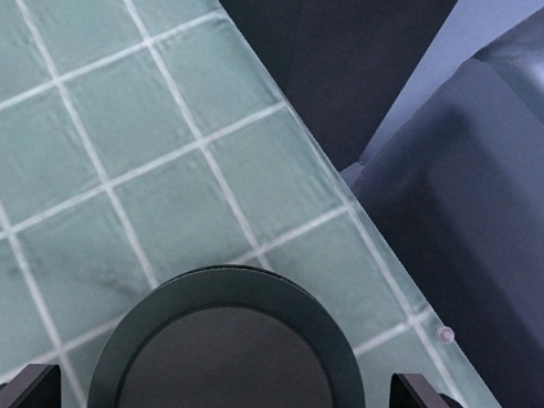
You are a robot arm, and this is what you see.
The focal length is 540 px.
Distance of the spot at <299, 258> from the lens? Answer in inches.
7.8 in
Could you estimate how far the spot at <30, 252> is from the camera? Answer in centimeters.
19.3 cm
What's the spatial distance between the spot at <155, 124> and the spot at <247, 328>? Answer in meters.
0.113 m
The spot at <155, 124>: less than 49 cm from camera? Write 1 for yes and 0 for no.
1
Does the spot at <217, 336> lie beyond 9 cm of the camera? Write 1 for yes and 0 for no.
1
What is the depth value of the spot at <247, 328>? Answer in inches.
4.8 in
